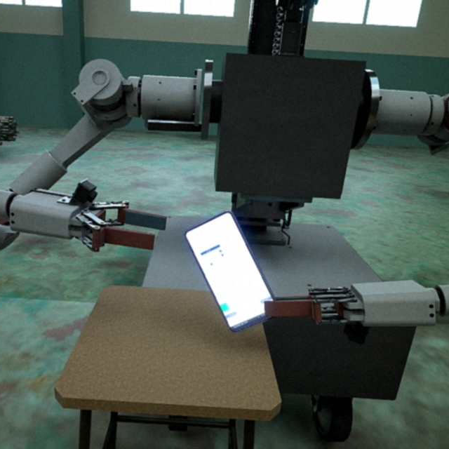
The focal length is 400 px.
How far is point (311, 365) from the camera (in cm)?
81.2
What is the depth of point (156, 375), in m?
0.535
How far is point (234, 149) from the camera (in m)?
0.815
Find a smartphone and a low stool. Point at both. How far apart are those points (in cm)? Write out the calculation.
Smartphone: at (229, 269), depth ~ 56.3 cm
Low stool: at (182, 341), depth ~ 60.9 cm
Difference in the image plane ~ 13.3 cm
Depth difference = 60.9 - 56.3 = 4.6 cm
Total distance = sqrt(difference in the image plane**2 + depth difference**2) = sqrt(13.3**2 + 4.6**2) = 14.1 cm
